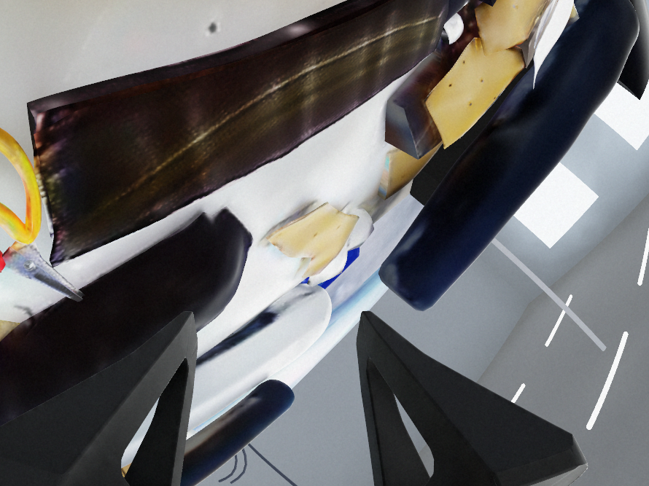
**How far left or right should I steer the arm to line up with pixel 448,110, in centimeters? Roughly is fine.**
My estimate is 23 cm right.

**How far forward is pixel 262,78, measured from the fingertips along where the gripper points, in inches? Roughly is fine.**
Around 7 in forward.

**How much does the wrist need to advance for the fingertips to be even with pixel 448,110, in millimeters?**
383 mm forward.

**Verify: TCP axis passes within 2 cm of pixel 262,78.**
No.

